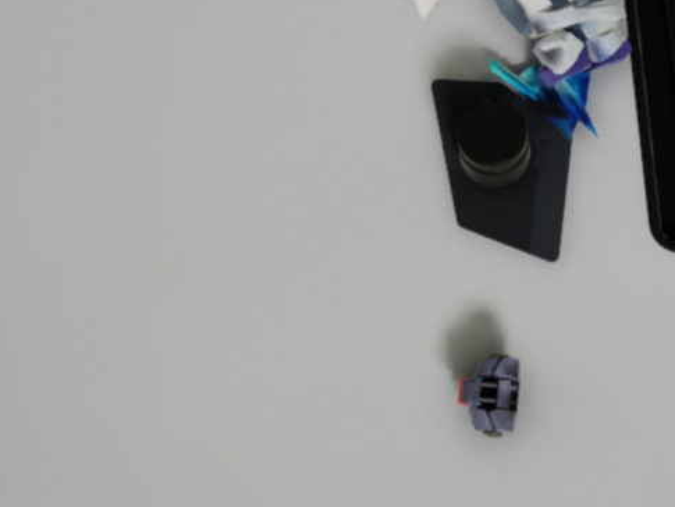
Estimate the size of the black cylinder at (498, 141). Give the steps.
Actual size ≈ 2.9 cm
Endpoints: (457, 146), (528, 139)
Size in the image = sqrt((528 - 457)^2 + (146 - 139)^2) = 71 px
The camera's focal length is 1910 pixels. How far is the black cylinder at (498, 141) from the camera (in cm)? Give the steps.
Depth = focal length * actual size / size in the image = 1910 * 2.9 / 71 = 78.0 cm
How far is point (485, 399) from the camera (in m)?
0.75
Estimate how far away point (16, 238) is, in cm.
81.3
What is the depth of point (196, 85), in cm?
83.5
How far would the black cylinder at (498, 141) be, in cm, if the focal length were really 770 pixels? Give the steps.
Depth = focal length * actual size / size in the image = 770 * 2.9 / 71 = 31.5 cm
